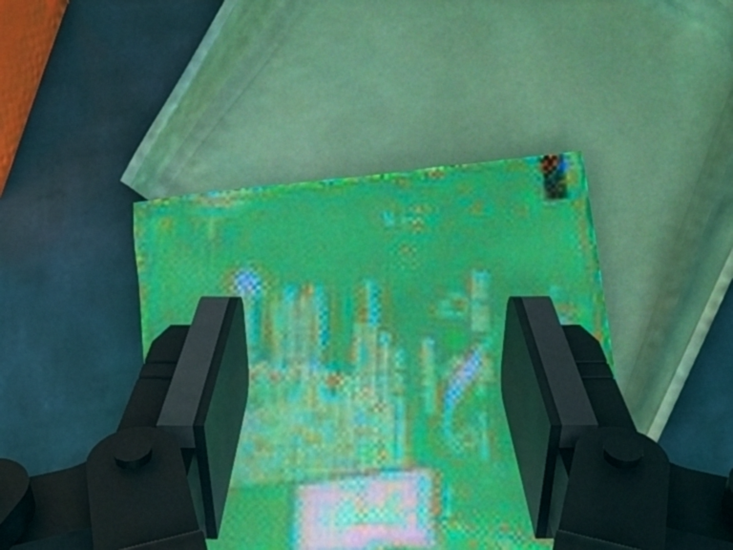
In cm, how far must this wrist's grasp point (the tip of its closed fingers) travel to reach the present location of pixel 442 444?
3.4

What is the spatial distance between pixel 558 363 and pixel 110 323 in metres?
0.10

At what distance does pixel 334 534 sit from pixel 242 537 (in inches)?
0.73

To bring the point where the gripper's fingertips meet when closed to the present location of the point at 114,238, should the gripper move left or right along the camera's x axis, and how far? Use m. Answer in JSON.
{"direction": "left", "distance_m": 0.058}

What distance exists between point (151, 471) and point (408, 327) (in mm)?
81

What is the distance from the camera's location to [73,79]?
0.659 feet

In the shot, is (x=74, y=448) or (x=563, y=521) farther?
(x=74, y=448)

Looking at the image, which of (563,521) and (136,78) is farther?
(136,78)

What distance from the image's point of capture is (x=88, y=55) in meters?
0.20

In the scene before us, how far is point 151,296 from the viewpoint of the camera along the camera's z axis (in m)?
0.19

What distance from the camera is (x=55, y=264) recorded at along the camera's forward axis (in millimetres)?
194

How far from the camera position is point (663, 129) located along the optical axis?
19.7cm

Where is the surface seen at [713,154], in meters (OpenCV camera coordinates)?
(0.078, -0.027, 0.196)

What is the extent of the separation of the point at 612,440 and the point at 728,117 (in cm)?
11.2

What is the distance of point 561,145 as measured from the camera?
19.7 centimetres

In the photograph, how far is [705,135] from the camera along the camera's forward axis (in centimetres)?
19.7

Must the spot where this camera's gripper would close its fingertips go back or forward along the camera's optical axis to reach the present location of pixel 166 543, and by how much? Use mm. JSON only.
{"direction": "back", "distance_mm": 59}

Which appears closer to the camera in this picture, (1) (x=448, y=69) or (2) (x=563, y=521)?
(2) (x=563, y=521)

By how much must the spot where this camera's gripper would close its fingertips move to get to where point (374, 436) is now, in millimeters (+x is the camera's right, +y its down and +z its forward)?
(0, 19, 22)

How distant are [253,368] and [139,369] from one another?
1.06 inches

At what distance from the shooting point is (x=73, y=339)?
0.19 metres

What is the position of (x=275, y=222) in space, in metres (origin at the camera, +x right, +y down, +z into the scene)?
(-0.020, -0.011, 0.191)

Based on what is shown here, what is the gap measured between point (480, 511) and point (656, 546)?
79mm

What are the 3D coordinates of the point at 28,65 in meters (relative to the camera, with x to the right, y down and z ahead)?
(-0.074, -0.046, 0.192)

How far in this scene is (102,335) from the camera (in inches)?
7.52
